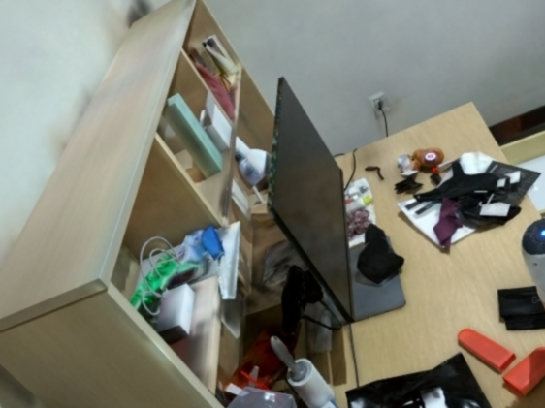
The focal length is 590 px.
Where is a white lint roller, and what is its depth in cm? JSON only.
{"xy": [312, 386], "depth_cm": 123.7}
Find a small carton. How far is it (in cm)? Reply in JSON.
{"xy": [181, 312], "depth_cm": 99.4}
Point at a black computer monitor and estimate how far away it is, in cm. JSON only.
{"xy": [310, 166], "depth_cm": 142.2}
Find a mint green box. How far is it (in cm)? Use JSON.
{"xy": [210, 164], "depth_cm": 135.6}
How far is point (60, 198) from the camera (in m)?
1.023
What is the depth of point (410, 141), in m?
1.877
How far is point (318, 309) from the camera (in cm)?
152.0
